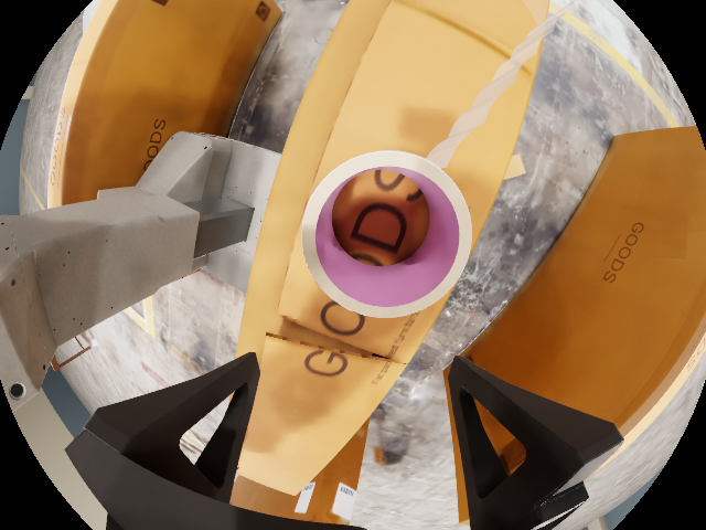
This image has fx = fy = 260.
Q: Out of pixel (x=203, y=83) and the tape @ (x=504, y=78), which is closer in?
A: tape @ (x=504, y=78)
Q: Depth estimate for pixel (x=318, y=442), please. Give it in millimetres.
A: 333
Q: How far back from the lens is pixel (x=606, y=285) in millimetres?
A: 473
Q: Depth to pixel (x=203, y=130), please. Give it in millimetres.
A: 791
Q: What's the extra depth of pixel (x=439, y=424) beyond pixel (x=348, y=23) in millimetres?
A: 998
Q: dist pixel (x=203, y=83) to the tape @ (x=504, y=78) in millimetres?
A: 994
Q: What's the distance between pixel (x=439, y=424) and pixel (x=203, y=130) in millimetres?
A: 1816
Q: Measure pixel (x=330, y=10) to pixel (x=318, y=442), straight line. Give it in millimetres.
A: 1441
